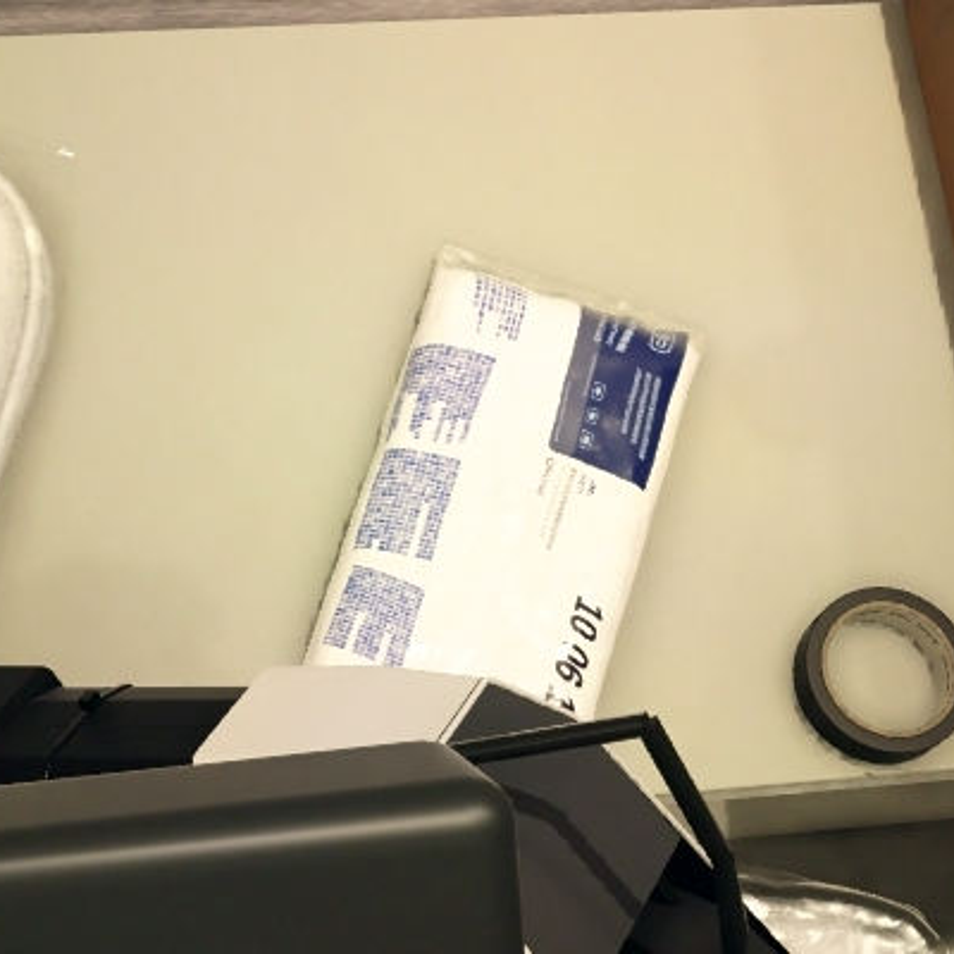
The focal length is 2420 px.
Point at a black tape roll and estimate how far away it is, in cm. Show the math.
Pixel: (890, 611)
Edges: (820, 613), (946, 738)
Size in pixels = sqrt((946 - 820)^2 + (738 - 613)^2) = 177 px
Real size ≈ 6.2 cm
Distance from the camera = focal length * real size / size in pixels = 2420 * 6.2 / 177 = 84.8 cm
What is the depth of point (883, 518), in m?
0.907
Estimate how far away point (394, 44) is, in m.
0.961
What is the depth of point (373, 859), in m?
0.316
